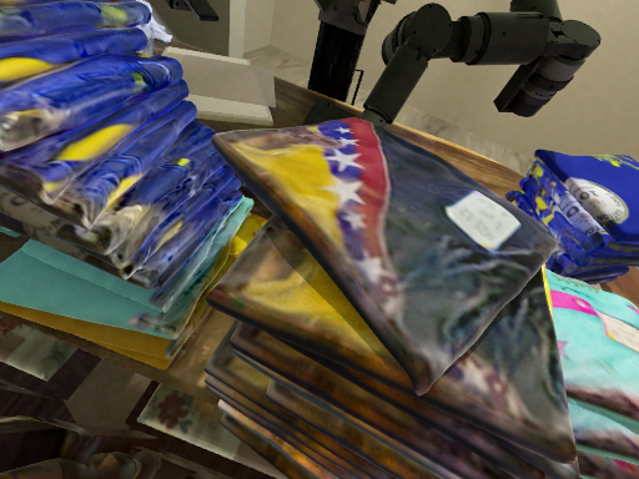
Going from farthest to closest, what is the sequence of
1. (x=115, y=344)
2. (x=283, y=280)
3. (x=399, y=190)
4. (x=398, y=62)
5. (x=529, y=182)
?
(x=529, y=182) → (x=398, y=62) → (x=115, y=344) → (x=399, y=190) → (x=283, y=280)

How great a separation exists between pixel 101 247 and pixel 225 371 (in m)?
0.126

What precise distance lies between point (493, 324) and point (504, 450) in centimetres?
6.6

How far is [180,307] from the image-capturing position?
0.303 meters

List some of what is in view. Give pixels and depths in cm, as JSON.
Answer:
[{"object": "folded blue fabric", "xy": [607, 191], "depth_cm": 43.4}, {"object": "dark shirt pack", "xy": [437, 450], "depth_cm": 18.0}]

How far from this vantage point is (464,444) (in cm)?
17.8

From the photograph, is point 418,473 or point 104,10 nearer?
point 418,473

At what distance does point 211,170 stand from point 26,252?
0.613 feet

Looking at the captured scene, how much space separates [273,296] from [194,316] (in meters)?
0.182

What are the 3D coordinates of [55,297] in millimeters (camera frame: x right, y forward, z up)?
(-236, 283, -52)

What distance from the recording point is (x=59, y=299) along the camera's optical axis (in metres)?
0.283

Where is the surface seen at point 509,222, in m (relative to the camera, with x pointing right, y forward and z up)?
(0.147, 0.244, 0.013)

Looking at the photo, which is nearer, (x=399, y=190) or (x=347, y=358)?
(x=347, y=358)

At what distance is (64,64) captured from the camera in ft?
0.757

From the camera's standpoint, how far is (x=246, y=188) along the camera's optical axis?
50.5cm

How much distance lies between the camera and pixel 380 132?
31.9 cm

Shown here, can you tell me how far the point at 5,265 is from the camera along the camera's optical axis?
0.295 meters

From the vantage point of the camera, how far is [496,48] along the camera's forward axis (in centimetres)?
44.3
